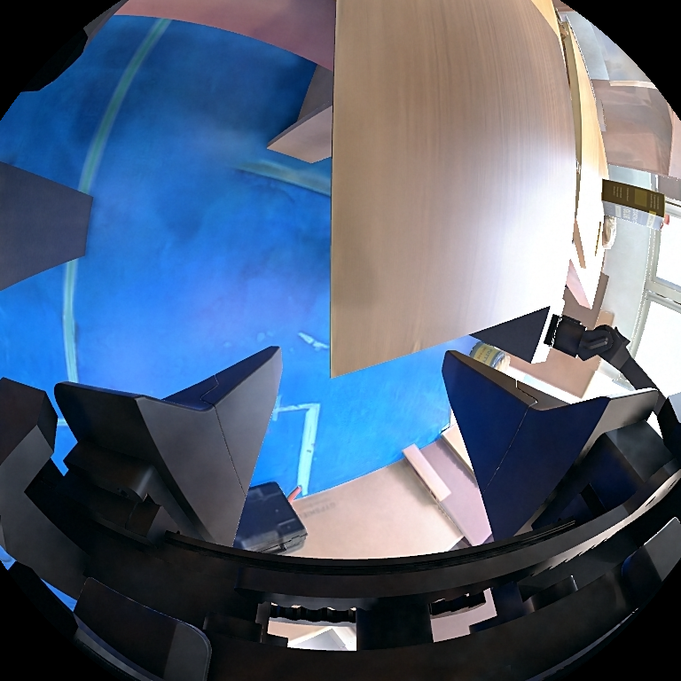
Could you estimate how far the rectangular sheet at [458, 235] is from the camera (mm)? 141 mm.
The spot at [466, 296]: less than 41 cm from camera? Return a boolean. True
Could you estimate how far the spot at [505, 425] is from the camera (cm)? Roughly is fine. 7 cm.
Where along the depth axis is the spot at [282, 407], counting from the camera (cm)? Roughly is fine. 93 cm.
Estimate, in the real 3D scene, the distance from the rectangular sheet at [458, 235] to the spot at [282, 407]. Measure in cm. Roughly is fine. 88 cm.
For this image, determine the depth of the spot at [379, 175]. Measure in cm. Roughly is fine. 10 cm.
